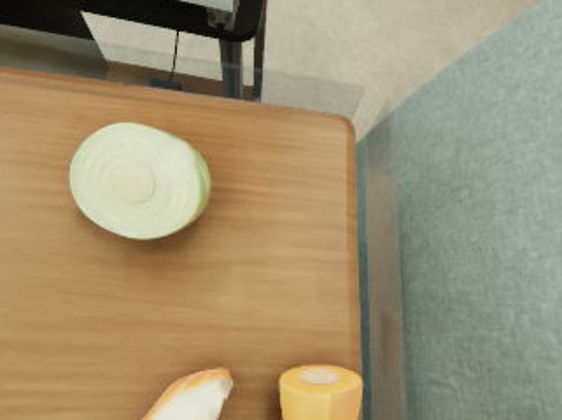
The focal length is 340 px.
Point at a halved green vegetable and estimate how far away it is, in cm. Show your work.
Pixel: (126, 182)
Endpoints: (71, 159), (206, 204)
Apparent size = sqrt((206 - 71)^2 + (204 - 159)^2) = 142 px
Physical size: about 6.2 cm
Distance from the camera = focal length * physical size / apparent size = 340 * 6.2 / 142 = 14.8 cm
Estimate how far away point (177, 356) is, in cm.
15.8
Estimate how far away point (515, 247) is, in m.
0.191
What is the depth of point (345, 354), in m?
0.174
